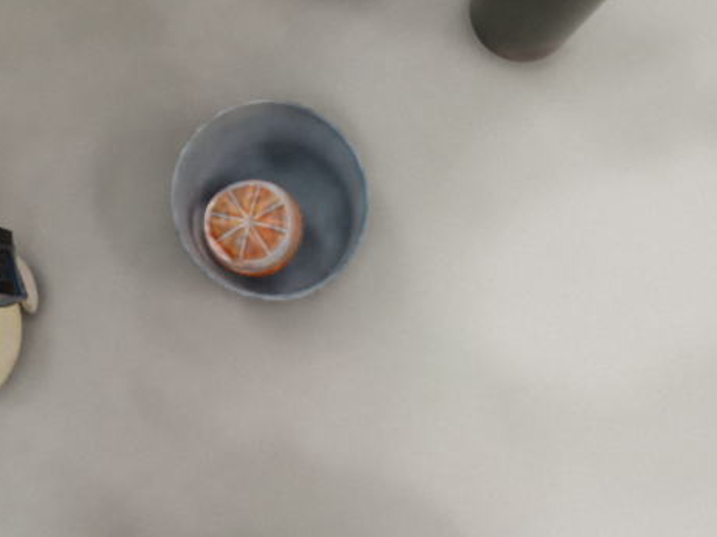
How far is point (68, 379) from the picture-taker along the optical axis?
18.03 inches

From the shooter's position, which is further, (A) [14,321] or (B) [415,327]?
(B) [415,327]

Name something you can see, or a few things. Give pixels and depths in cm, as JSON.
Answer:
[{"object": "halved orange", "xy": [262, 225], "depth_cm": 43.3}]

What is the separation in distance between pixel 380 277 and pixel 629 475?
0.198m

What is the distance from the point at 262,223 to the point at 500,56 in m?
0.193

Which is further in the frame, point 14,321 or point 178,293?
point 178,293

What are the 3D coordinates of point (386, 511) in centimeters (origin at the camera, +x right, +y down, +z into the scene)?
(1.7, 14.8, 46.2)

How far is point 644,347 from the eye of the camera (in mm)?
484

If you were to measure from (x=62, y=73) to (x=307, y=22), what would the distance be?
0.516ft

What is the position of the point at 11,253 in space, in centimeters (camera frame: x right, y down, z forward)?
(-14.5, -0.6, 31.8)

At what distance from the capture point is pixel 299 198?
476 mm

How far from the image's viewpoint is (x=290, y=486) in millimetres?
460

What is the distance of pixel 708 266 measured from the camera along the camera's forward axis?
1.619 ft

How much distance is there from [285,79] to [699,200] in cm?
27.7

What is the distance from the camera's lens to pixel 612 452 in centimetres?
47.5

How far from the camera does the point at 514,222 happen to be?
48.8cm

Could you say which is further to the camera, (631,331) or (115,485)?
(631,331)

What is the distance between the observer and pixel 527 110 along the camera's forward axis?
49.7 centimetres
